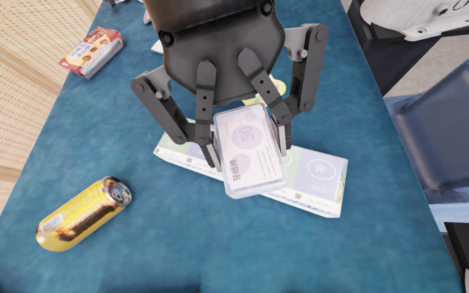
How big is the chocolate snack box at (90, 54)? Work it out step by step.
Actual span ≈ 14.6 cm
Edge pixels: (72, 71), (117, 30)
Span in pixels = √((117 - 72)² + (71 - 30)²) = 61 px
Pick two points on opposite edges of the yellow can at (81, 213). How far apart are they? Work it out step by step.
Actual span ≈ 5.8 cm
Edge pixels: (71, 199), (94, 231)
Span in pixels = √((94 - 71)² + (231 - 199)²) = 39 px
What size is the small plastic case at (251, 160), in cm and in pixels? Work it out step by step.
Actual span ≈ 9.2 cm
Edge pixels: (239, 107), (259, 194)
Span in pixels = √((259 - 239)² + (194 - 107)²) = 89 px
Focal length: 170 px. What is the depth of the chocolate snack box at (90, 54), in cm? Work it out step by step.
Depth = focal length × actual span / span in pixels = 170 × 14.6 / 61 = 40.7 cm
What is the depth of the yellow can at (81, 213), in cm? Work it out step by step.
Depth = focal length × actual span / span in pixels = 170 × 5.8 / 39 = 25.3 cm
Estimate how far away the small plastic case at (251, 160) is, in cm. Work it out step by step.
Depth = focal length × actual span / span in pixels = 170 × 9.2 / 89 = 17.6 cm
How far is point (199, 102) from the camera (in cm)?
12.4
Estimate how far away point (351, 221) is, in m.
0.236
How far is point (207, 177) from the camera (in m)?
0.292
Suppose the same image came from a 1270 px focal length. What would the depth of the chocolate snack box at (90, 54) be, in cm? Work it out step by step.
Depth = focal length × actual span / span in pixels = 1270 × 14.6 / 61 = 304.0 cm
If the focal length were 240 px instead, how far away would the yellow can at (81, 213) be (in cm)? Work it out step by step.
Depth = focal length × actual span / span in pixels = 240 × 5.8 / 39 = 35.7 cm
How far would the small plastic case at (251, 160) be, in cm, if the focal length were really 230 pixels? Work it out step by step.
Depth = focal length × actual span / span in pixels = 230 × 9.2 / 89 = 23.8 cm
